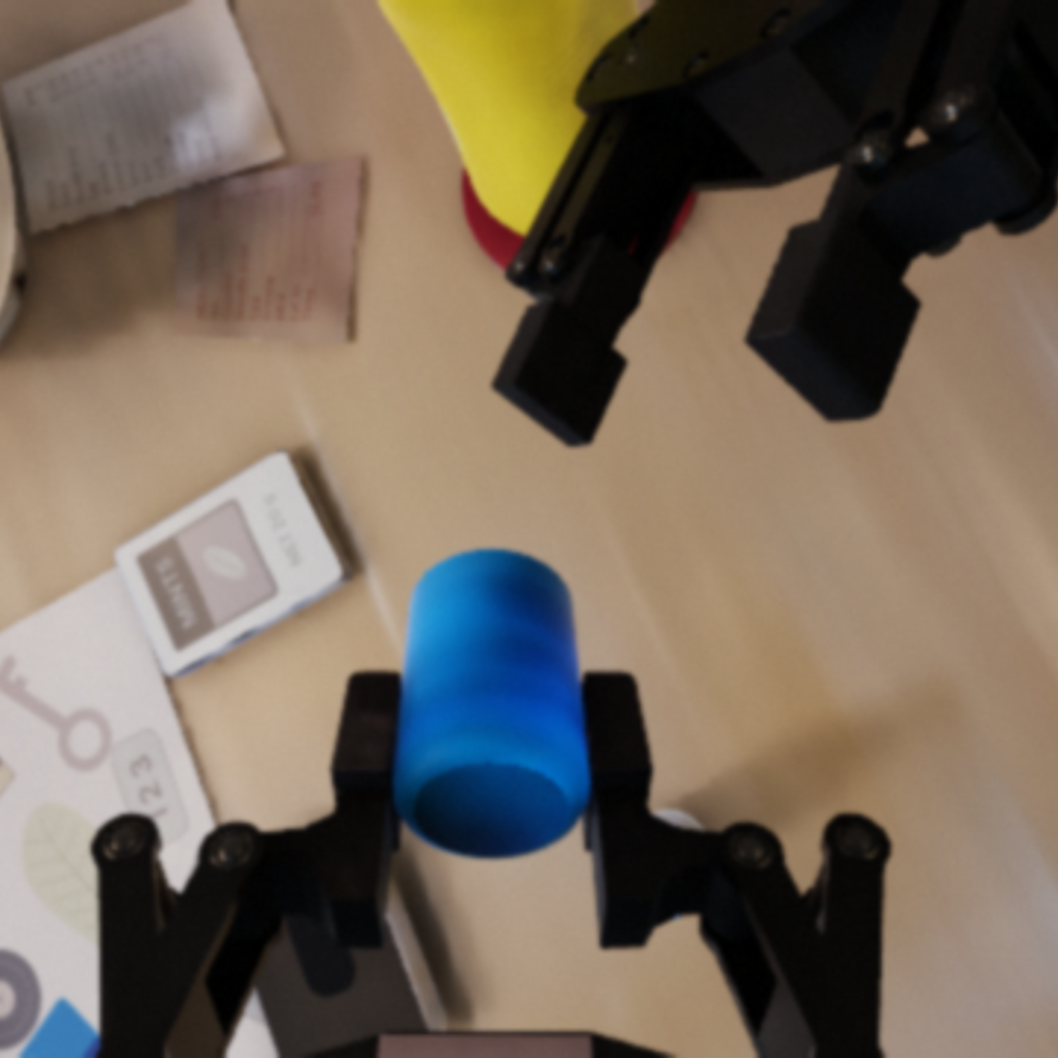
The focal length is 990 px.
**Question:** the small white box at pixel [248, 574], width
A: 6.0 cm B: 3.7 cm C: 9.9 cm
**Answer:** A

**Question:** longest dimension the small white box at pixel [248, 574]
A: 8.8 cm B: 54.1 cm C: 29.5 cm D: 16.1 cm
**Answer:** A

